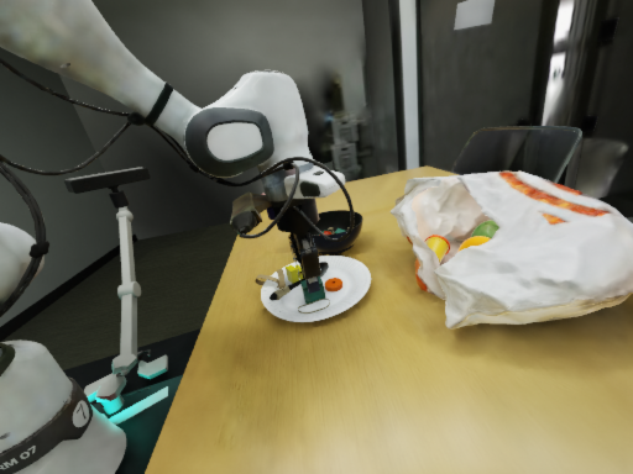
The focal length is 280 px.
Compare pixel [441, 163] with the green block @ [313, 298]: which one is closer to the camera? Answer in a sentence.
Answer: Looking at pixel [441, 163] and the green block @ [313, 298], what sits nearer the lens is the green block @ [313, 298].
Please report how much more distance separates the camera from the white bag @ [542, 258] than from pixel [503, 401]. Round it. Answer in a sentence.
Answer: The extra depth of the white bag @ [542, 258] over pixel [503, 401] is 5 cm.
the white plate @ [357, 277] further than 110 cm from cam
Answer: No.
